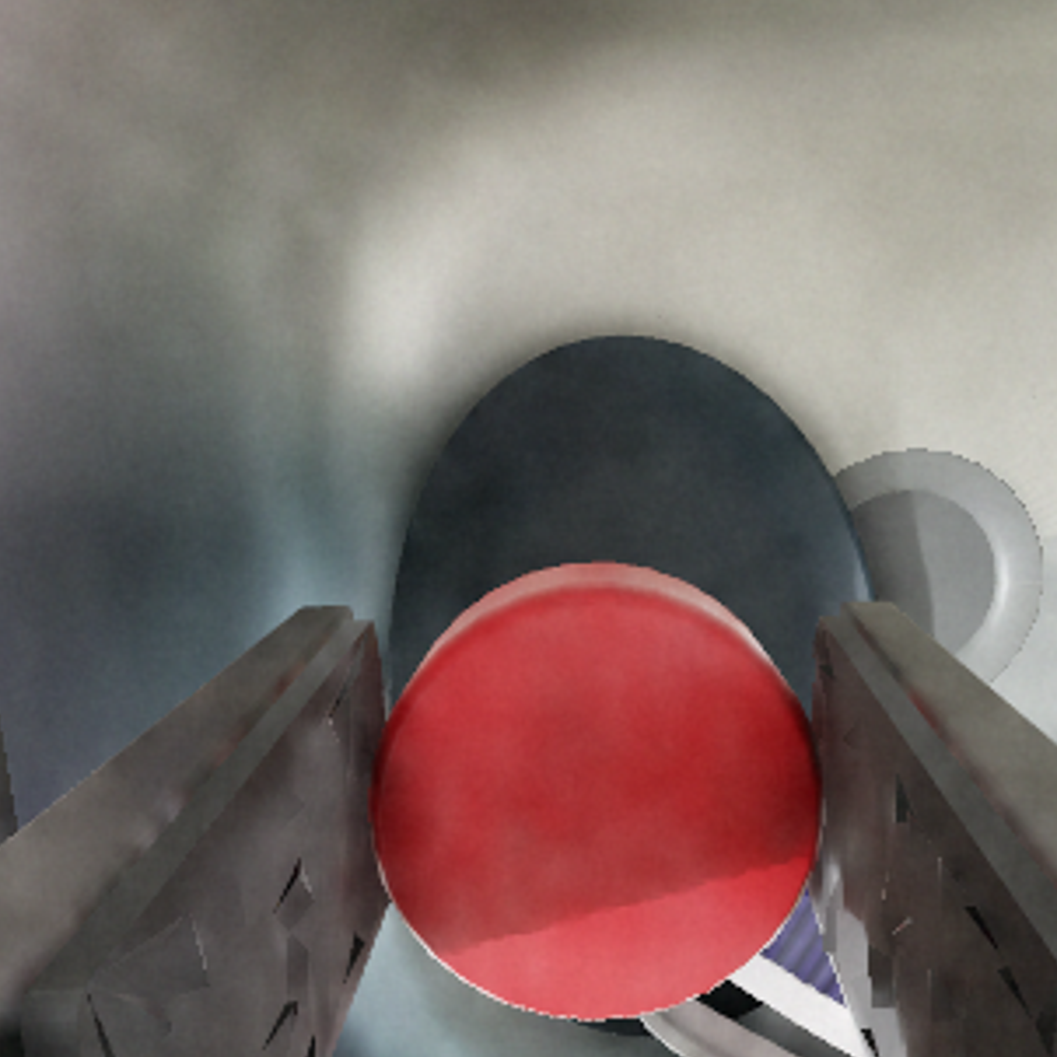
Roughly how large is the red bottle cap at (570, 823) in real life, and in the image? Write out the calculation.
True size ≈ 3.3 cm
Opposite edges: (436, 958), (755, 638)
Size in pixels = √((755 − 436)² + (958 − 638)²) = 452 px
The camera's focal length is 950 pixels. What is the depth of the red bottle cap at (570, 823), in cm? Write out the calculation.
Depth = focal length × true size ÷ size in pixels = 950 × 3.3 ÷ 452 = 6.9 cm
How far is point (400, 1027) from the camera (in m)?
0.29
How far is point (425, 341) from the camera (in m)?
0.28
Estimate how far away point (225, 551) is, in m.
0.22
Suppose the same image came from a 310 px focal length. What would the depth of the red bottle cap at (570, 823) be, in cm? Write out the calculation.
Depth = focal length × true size ÷ size in pixels = 310 × 3.3 ÷ 452 = 2.3 cm
